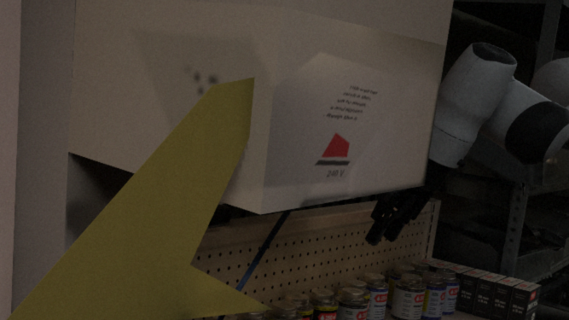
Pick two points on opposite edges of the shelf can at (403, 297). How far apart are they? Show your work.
Real size ≈ 6.3 cm
Edges: (393, 296), (422, 301)
Size in pixels = √((422 - 393)² + (301 - 296)²) = 29 px
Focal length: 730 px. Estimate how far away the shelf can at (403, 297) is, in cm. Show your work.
Distance from the camera = focal length · real size / size in pixels = 730 · 6.3 / 29 = 158.6 cm
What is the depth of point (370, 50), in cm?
70.7
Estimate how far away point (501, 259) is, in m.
1.76
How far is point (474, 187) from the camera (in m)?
1.76
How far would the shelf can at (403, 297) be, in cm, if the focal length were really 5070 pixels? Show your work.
Distance from the camera = focal length · real size / size in pixels = 5070 · 6.3 / 29 = 1101.4 cm
